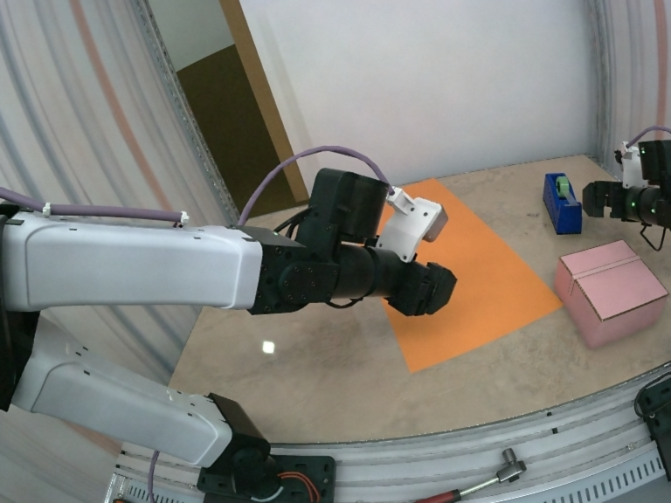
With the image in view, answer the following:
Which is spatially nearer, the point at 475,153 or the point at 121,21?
the point at 121,21

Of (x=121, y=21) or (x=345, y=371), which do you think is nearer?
(x=345, y=371)

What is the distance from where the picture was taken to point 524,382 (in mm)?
374

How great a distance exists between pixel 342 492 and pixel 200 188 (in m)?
0.852

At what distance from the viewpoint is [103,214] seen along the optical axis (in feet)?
0.573

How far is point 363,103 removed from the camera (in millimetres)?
853

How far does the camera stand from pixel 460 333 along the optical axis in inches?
18.84

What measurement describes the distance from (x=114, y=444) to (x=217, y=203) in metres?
0.751

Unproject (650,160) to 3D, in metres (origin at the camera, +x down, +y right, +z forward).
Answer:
(-0.127, 0.440, 0.297)

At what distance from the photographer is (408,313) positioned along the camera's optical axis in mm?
365

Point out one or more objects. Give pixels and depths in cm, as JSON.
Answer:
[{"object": "blue tape dispenser", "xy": [556, 182], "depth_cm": 63.2}, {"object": "pink box", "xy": [615, 311], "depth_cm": 32.7}]

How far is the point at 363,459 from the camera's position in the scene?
365 mm

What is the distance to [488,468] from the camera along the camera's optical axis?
0.309 metres

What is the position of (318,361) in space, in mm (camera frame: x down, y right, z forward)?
(180, -28, 520)

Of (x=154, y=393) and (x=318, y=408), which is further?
(x=318, y=408)

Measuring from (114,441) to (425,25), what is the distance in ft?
3.818

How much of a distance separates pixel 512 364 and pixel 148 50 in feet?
3.595

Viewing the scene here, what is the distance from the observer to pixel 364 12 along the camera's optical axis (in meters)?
0.694
